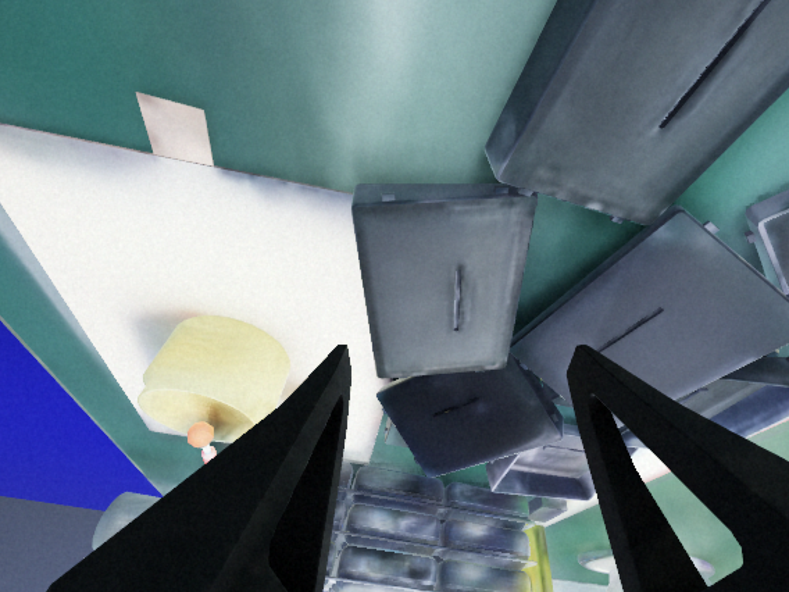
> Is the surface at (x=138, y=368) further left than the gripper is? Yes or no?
yes
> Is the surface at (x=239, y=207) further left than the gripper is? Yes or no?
yes
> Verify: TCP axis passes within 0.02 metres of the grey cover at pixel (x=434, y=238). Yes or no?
no
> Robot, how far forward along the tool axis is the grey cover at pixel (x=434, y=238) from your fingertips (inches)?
0.9 inches
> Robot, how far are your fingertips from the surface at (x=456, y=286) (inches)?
1.0 inches
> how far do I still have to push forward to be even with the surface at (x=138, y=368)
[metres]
0.067 metres
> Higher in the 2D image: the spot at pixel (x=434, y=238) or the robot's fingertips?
the spot at pixel (x=434, y=238)
